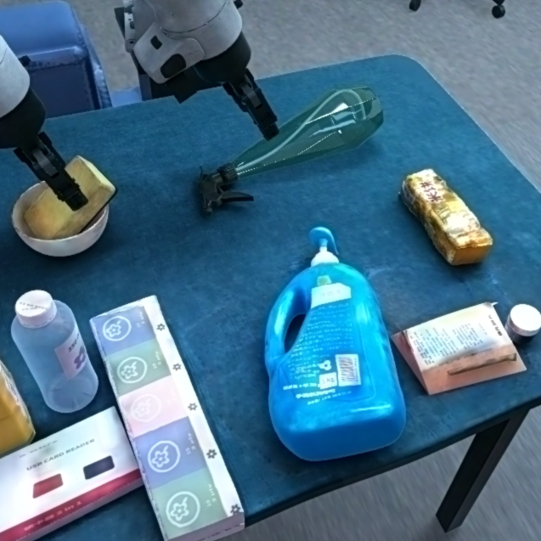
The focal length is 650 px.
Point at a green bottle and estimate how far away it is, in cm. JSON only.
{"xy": [336, 121], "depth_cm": 97.2}
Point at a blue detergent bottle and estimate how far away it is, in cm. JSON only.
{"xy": [346, 397], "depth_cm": 65.3}
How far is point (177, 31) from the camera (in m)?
0.731
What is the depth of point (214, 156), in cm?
101.3
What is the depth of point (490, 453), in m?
1.065
